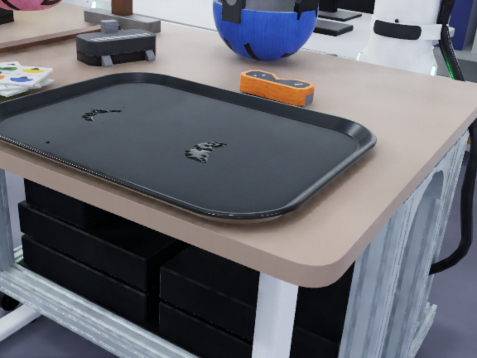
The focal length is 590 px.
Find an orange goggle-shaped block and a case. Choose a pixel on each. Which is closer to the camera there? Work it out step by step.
Orange goggle-shaped block: at (291, 96), depth ≈ 69.5 cm
Case: at (93, 54), depth ≈ 79.9 cm
Compare the depths: 69.5 < 79.9
Answer: orange goggle-shaped block
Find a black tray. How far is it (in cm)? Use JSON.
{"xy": [156, 119], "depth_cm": 62.2}
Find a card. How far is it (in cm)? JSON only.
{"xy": [22, 79], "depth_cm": 66.8}
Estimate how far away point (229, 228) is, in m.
0.432
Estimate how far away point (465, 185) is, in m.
1.129
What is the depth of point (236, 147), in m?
0.566
